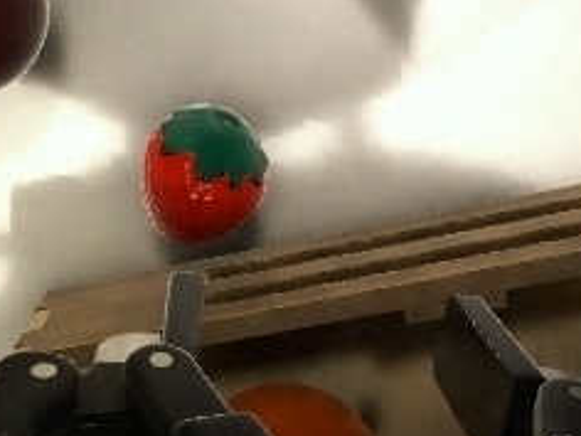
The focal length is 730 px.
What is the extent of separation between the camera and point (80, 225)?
27.0 cm

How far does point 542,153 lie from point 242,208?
115 millimetres

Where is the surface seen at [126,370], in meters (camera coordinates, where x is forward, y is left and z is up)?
(0.116, 0.027, -0.025)

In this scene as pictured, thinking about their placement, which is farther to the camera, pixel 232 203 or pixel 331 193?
pixel 331 193

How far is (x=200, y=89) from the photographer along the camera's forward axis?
0.257 meters

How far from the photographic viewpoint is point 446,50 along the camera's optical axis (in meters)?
0.261

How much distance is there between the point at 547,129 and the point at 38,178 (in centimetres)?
18.5

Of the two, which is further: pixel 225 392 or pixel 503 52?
pixel 225 392

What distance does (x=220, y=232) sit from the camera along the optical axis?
0.777ft

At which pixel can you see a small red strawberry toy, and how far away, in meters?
(188, 195), 0.223 meters

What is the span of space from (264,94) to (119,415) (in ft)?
0.546

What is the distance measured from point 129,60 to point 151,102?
17mm

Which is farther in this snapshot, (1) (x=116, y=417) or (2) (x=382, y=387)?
(2) (x=382, y=387)

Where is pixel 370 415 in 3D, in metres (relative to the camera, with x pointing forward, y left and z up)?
(0.301, -0.031, -0.079)

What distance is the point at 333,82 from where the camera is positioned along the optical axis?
0.855 feet

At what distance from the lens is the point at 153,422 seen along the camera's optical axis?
10.6 cm

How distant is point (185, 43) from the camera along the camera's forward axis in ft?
0.825

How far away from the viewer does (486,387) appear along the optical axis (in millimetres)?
147
